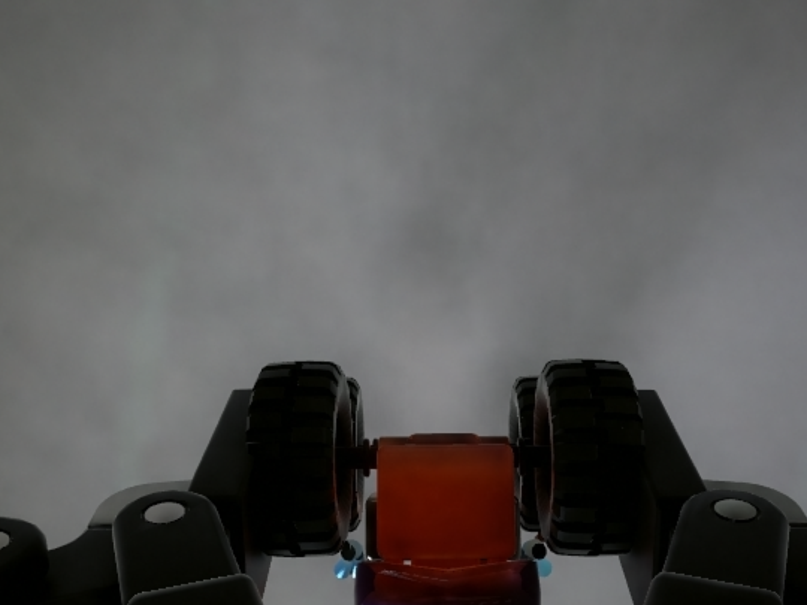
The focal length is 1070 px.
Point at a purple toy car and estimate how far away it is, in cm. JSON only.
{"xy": [496, 480], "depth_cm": 14.5}
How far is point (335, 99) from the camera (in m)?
0.22
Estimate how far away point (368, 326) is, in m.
0.23
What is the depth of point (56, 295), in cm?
22.9
